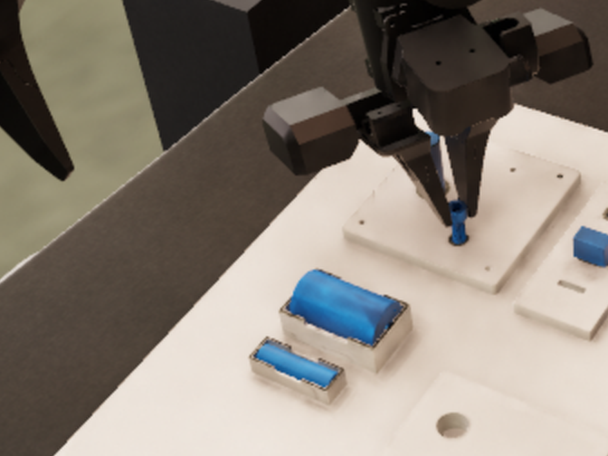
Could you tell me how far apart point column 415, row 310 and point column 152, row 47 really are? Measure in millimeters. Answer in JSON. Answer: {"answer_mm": 462}
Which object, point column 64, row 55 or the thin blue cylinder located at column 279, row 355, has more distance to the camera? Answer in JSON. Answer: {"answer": "point column 64, row 55"}
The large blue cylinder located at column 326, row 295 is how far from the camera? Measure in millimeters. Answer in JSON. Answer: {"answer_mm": 878}
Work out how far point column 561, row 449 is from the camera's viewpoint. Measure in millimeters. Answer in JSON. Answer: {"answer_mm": 797}
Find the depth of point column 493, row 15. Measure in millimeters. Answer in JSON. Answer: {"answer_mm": 1112}
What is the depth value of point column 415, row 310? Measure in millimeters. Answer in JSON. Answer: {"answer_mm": 902}
